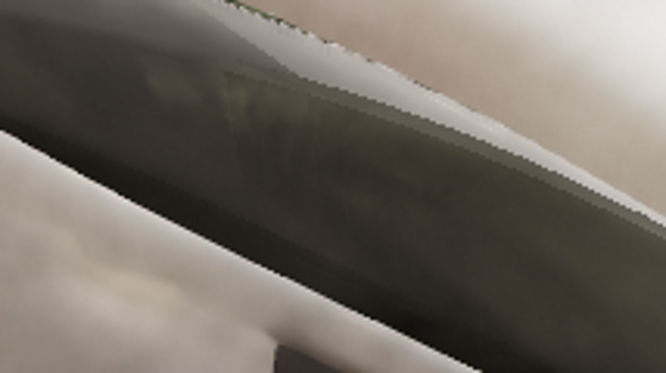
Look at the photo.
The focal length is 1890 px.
Prompt: Which is nearer in depth, pixel (x=633, y=212) or pixel (x=17, y=32)? Reply in plain English.
Response: pixel (x=17, y=32)

Prompt: What's the range from the camera to pixel (x=543, y=362)? Reply in plain English.
Response: That's 20.8 centimeters.

Prompt: what is distance of pixel (x=415, y=231) to the camera
Reply in plain English.
Response: Approximately 20.5 centimeters.

Prompt: Answer this for the image: pixel (x=577, y=188) closer to the camera than pixel (x=26, y=340)?
Response: No.

